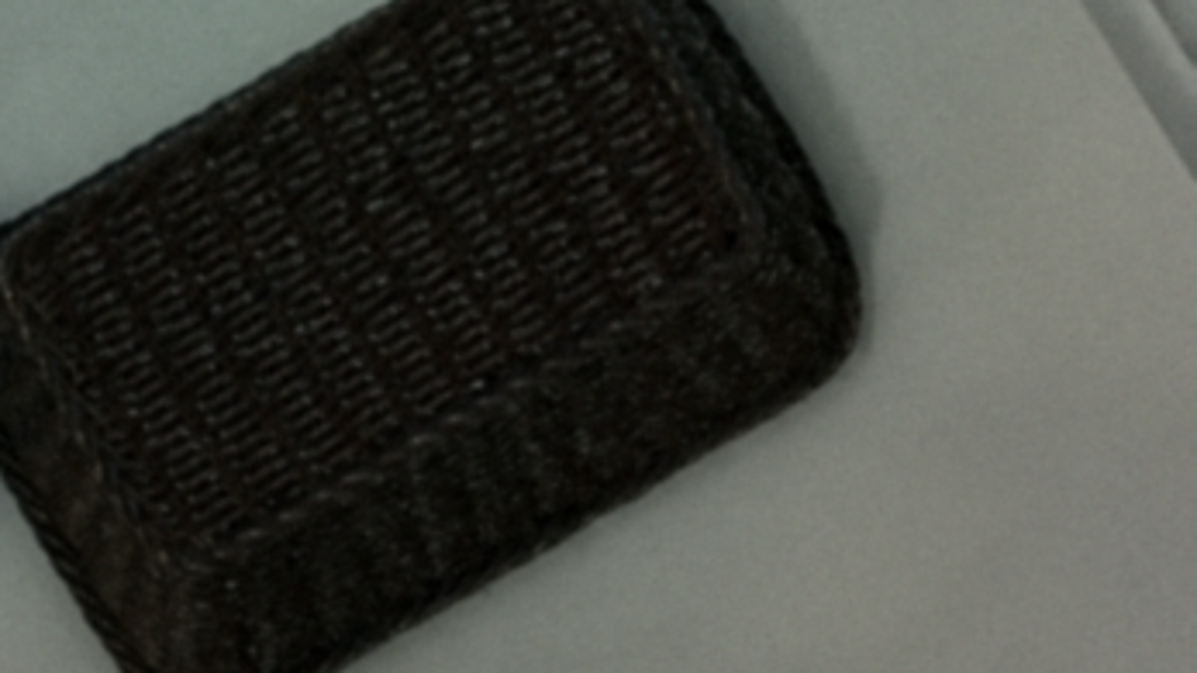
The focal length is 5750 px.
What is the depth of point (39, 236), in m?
1.956
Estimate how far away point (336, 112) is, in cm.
196.8
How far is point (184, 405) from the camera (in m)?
1.938
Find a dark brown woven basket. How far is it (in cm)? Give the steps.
Position in the image: (463, 512)
Edges: (31, 528), (772, 98)
Apparent size = sqrt((772 - 31)**2 + (528 - 98)**2) = 857 px
True size ~ 30.0 cm
Distance = focal length * true size / apparent size = 5750 * 30.0 / 857 = 201.3 cm
